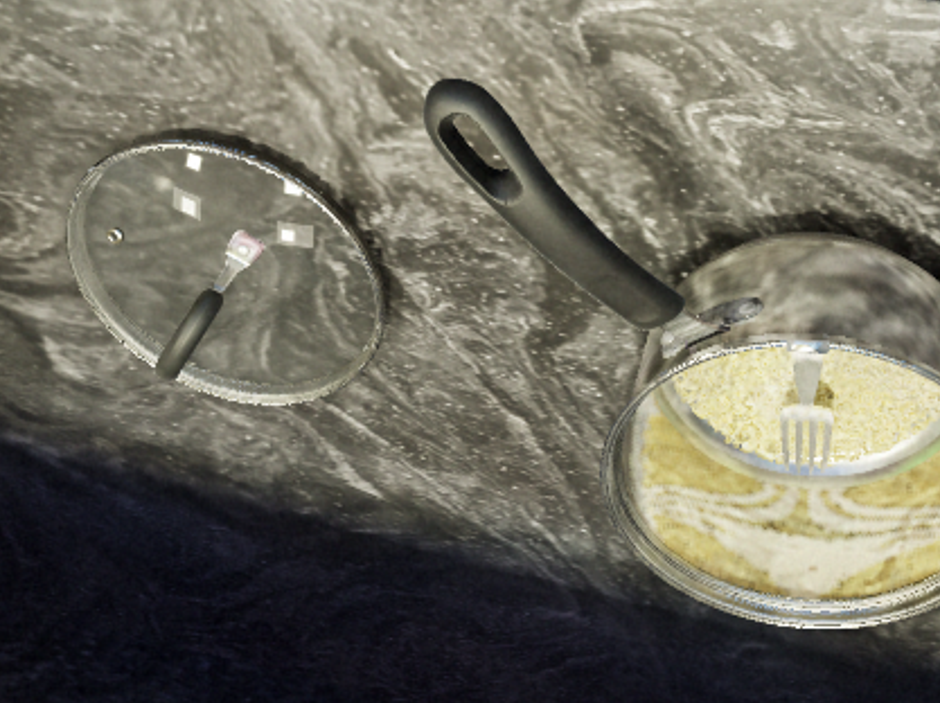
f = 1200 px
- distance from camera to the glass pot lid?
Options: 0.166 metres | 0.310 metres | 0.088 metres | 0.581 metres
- 0.581 metres
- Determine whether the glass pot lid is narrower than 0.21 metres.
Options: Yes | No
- Yes
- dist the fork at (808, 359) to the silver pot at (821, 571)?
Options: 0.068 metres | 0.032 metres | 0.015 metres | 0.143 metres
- 0.143 metres
